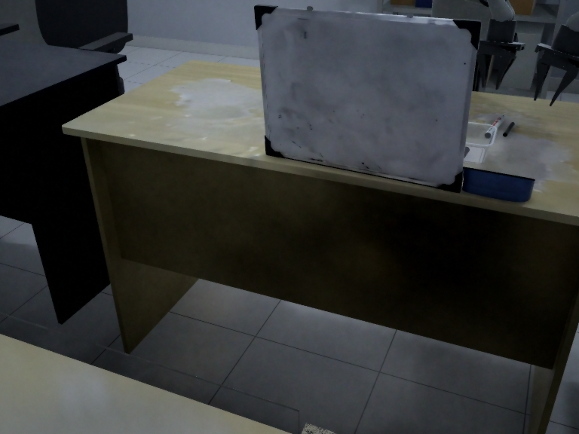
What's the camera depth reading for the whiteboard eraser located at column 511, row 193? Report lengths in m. 1.06 meters
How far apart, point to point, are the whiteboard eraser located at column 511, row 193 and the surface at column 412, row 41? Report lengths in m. 0.32 meters
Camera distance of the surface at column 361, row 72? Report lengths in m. 1.07 meters
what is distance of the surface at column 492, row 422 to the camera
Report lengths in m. 1.57 meters
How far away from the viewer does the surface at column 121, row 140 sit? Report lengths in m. 1.36 meters
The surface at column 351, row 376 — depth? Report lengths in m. 1.72 meters
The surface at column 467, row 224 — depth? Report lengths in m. 1.21 meters
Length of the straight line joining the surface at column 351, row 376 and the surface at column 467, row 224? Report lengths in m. 0.70 meters
